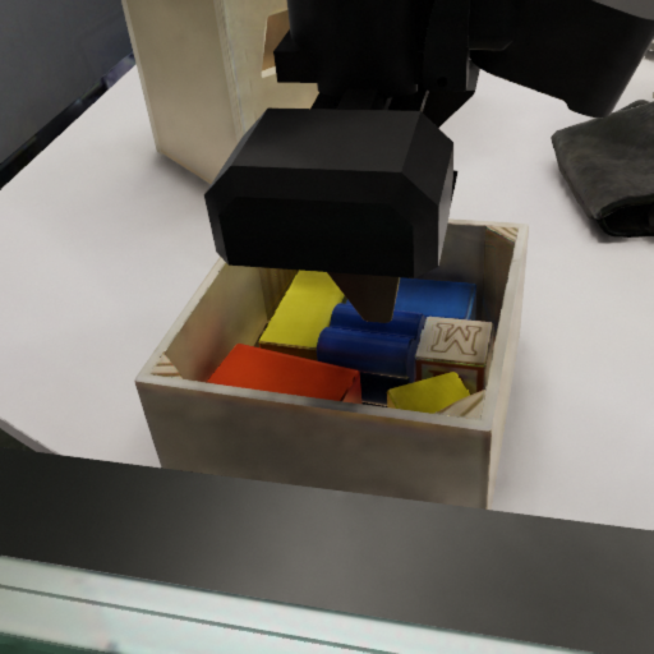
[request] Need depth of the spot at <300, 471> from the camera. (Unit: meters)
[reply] 0.293 metres
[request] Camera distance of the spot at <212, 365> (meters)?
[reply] 0.345 metres
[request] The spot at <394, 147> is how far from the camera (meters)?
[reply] 0.198 metres
